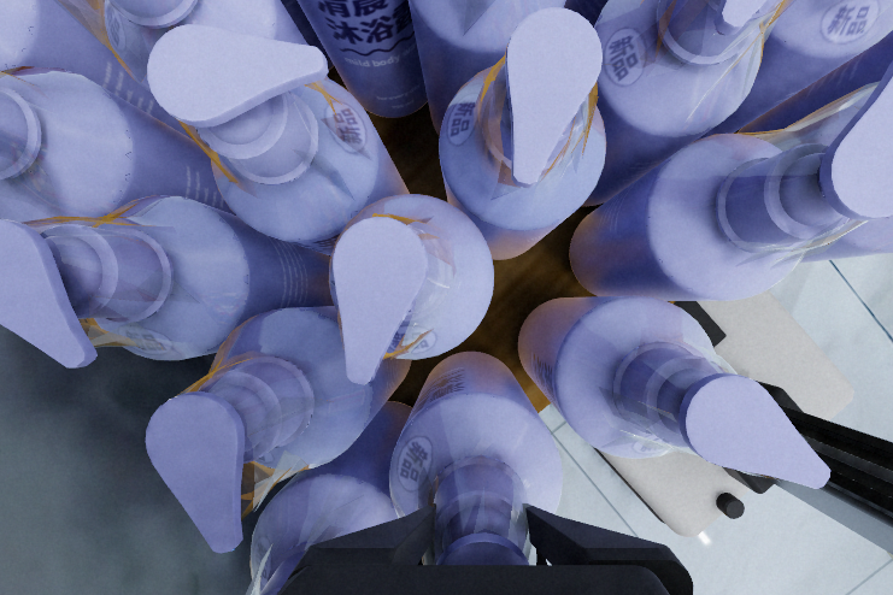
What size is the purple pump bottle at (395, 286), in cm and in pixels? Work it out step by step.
Real span ≈ 7.8 cm
Edge pixels: (331, 299), (493, 267)
Span in the image = √((493 - 331)² + (299 - 267)²) = 165 px
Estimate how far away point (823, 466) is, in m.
0.125
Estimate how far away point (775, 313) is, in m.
0.764
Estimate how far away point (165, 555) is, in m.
0.171
